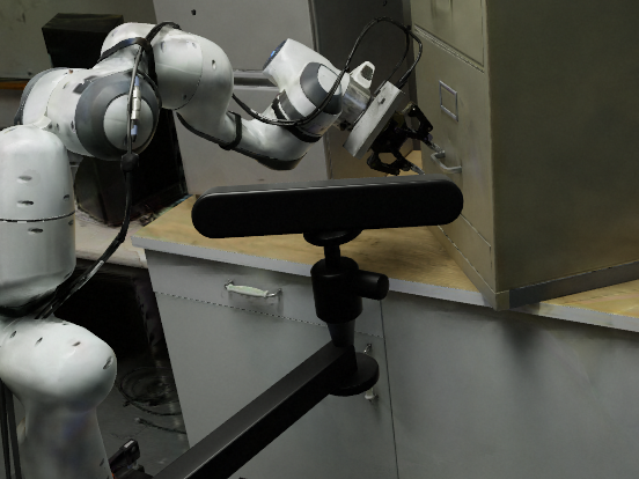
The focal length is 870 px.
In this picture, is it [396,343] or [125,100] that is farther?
[396,343]

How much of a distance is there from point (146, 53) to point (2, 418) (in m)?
0.497

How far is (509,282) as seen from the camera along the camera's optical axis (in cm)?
151.1

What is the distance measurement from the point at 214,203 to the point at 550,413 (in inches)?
50.10

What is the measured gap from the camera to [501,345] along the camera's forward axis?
165.5cm

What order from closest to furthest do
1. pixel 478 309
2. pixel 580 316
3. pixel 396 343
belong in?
pixel 580 316 → pixel 478 309 → pixel 396 343

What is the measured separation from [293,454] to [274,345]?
308 millimetres

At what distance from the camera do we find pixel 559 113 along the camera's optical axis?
1398 millimetres

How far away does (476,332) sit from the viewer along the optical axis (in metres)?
1.672

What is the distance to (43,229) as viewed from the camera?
108.3 centimetres

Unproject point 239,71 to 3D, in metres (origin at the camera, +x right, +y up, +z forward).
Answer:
(-0.171, 0.358, 1.857)

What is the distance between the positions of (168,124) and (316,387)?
6.809 feet

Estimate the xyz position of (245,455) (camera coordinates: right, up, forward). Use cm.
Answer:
(-4.5, -13.2, 54.3)

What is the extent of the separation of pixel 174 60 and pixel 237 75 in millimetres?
707

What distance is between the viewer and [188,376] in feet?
7.116

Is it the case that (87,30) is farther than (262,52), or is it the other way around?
(87,30)

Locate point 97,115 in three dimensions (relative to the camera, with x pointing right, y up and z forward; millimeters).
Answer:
(-264, 149, 1050)

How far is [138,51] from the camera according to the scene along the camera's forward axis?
1.096 metres

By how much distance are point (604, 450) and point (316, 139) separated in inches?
32.10

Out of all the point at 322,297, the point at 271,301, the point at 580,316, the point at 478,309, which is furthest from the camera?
the point at 271,301

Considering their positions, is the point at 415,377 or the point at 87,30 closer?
the point at 415,377

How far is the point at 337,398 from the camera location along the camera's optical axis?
194.2 centimetres

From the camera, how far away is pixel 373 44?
1.998 metres
